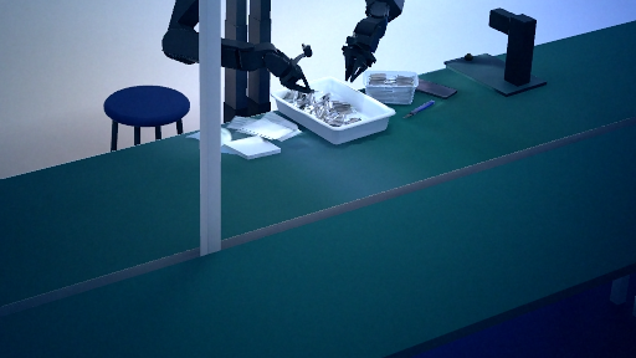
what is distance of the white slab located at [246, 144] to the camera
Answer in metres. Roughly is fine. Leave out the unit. 4.2
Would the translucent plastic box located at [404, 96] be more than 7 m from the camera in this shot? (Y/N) N
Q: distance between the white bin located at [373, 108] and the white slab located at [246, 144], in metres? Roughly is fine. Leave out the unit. 0.5
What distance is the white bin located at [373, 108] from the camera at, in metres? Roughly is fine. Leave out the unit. 4.4
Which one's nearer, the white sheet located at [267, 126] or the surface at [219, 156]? surface at [219, 156]
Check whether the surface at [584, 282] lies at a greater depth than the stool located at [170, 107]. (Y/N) N
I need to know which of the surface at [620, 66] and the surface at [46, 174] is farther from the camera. surface at [620, 66]
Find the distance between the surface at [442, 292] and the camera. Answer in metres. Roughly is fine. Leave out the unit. 3.5
